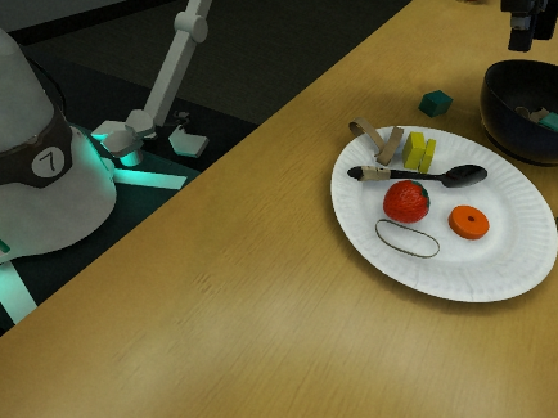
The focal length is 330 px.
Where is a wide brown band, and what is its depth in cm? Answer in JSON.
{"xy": [387, 156], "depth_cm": 37.3}
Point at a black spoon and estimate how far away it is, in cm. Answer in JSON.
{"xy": [455, 180], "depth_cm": 34.9}
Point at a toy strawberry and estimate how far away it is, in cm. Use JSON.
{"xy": [397, 206], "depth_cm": 30.2}
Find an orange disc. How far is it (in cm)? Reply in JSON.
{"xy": [473, 218], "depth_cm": 32.5}
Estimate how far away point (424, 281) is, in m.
0.274
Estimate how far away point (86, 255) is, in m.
0.408
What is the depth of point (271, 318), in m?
0.256
